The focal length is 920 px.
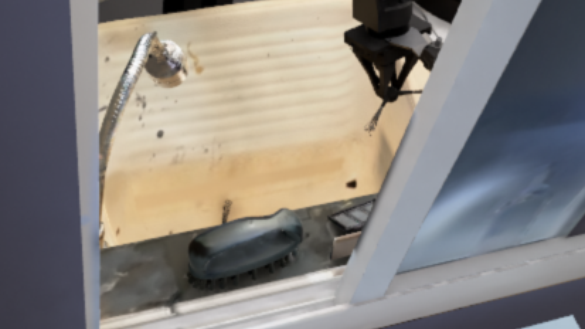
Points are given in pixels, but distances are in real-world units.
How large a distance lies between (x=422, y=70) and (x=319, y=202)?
26.3 centimetres

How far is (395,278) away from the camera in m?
0.974

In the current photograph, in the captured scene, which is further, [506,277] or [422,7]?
[422,7]

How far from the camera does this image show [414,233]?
0.853 meters

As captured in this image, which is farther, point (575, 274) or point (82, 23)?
point (575, 274)

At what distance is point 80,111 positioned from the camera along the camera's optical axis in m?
0.541

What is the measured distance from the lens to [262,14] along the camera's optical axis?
4.503 feet

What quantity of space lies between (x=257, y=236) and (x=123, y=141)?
41.4cm

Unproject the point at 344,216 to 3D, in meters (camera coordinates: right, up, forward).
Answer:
(0.061, -0.060, 1.072)

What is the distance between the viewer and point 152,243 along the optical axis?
102.6 cm

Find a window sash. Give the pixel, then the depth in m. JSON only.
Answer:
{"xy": [527, 56], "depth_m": 0.695}

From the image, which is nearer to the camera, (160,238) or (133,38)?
(160,238)

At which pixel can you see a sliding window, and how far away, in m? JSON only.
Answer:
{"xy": [235, 318], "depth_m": 0.968}

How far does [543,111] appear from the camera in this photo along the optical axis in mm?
777

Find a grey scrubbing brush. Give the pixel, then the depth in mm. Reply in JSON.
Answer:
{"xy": [276, 230], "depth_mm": 1021}

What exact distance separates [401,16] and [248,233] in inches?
14.67

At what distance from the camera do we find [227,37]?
136.2cm

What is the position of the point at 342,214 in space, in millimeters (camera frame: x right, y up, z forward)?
(58, -58, 1076)

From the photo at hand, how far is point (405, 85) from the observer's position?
1.344 meters

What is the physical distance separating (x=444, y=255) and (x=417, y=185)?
22.4 cm
